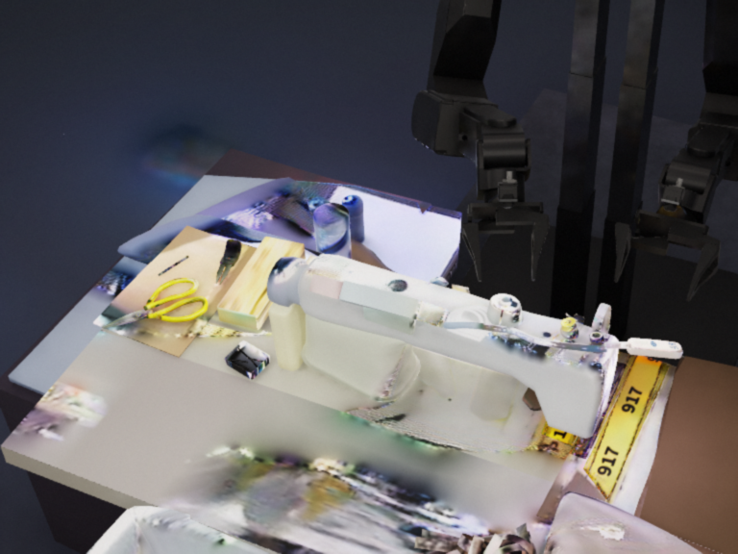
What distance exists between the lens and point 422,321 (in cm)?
178.5

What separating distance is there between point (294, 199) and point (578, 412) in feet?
3.488

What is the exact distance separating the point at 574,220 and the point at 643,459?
28.92 inches

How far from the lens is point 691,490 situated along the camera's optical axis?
1.818 m

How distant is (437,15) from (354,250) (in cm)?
57.8

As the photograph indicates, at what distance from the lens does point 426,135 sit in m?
2.053

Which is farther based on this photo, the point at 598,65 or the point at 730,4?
the point at 598,65

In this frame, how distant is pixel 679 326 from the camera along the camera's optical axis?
2749mm

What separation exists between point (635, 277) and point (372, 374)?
3.616 feet

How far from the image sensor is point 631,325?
108.57 inches

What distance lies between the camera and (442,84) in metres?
2.106

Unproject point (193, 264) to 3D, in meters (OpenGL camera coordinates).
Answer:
(-0.296, 0.022, -2.219)

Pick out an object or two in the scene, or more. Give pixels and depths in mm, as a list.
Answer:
- white thread spool [503,303]: 1777 mm
- white sewing machine [333,337]: 1931 mm
- cardboard sheet [200,241]: 2260 mm
- white elongated fixture [642,347]: 1715 mm

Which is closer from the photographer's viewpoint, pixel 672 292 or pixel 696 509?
pixel 696 509

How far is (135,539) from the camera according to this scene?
1838mm

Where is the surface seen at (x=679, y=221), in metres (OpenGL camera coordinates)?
(0.431, 0.077, -1.822)

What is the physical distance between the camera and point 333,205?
245.1 cm

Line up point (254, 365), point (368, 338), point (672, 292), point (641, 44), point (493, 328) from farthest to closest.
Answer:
1. point (672, 292)
2. point (641, 44)
3. point (254, 365)
4. point (368, 338)
5. point (493, 328)
